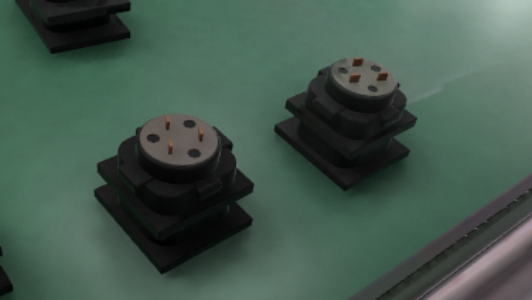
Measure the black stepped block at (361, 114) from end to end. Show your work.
Actual span ≈ 4.7 cm
Endpoints: (309, 162), (397, 82)
Span in pixels = sqrt((397 - 309)^2 + (162 - 82)^2) = 119 px
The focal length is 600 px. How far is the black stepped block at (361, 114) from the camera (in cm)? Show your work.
Depth = focal length * actual span / span in pixels = 600 * 4.7 / 119 = 23.7 cm
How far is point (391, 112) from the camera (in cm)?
23.6
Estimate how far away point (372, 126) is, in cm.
23.5
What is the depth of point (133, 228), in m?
0.212
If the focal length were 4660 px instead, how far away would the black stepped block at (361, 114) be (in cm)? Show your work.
Depth = focal length * actual span / span in pixels = 4660 * 4.7 / 119 = 184.1 cm
